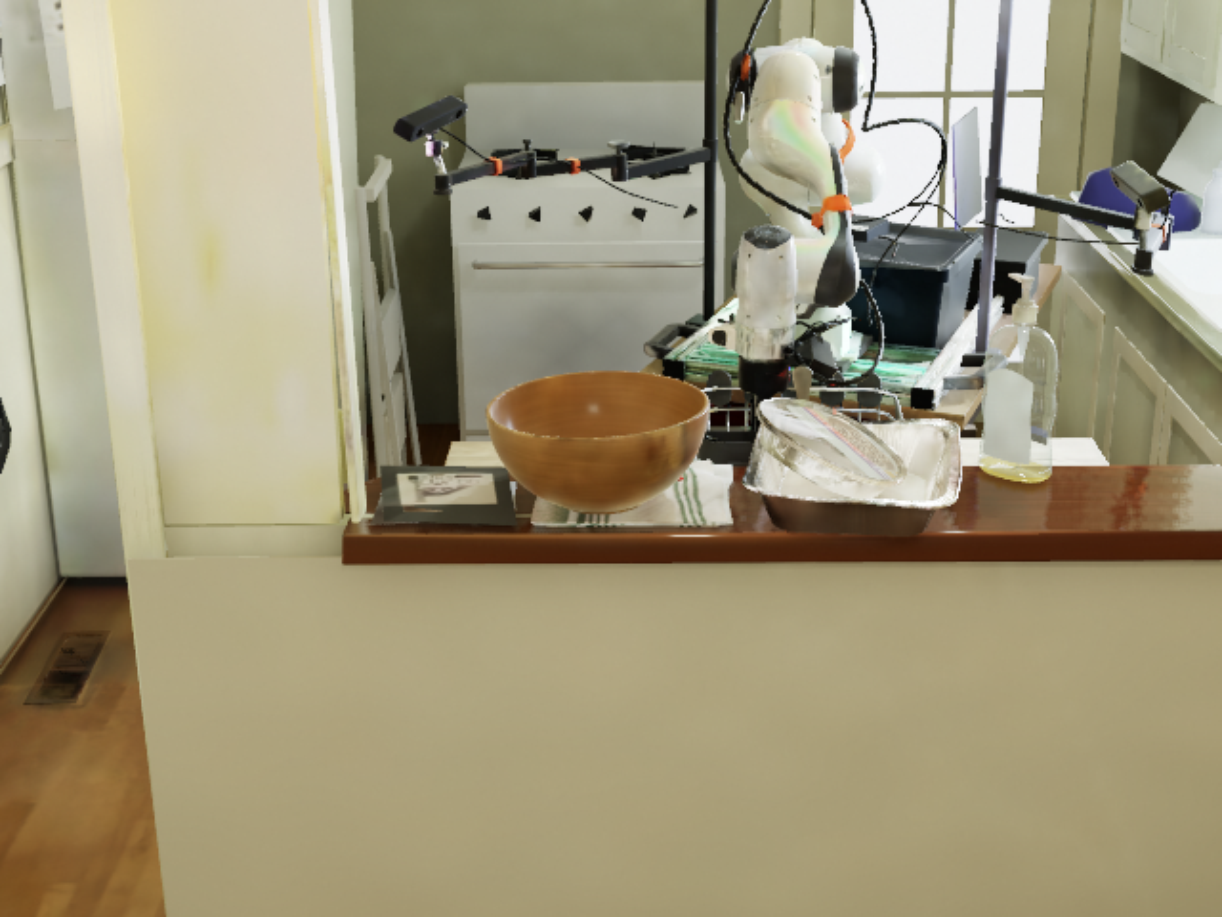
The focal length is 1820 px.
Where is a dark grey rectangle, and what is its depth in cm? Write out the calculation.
Position in the image: (480, 491)
Edges: (381, 495), (515, 495)
Apparent size = 515 − 381 = 134 px
Physical size ≈ 17.1 cm
Depth = focal length × physical size / apparent size = 1820 × 17.1 / 134 = 232.3 cm
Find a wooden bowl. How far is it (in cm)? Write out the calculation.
Position in the image: (602, 413)
Edges: (492, 442), (702, 442)
Apparent size = 702 − 492 = 210 px
Physical size ≈ 25.8 cm
Depth = focal length × physical size / apparent size = 1820 × 25.8 / 210 = 223.6 cm
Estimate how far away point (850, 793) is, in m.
2.398
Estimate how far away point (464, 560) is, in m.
2.245
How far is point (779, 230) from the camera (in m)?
2.580
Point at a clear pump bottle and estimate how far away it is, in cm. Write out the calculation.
Position in the image: (1032, 356)
Edges: (1014, 480), (1023, 323)
Apparent size = √((1023 − 1014)² + (480 − 323)²) = 157 px
Physical size ≈ 20.8 cm
Depth = focal length × physical size / apparent size = 1820 × 20.8 / 157 = 241.1 cm
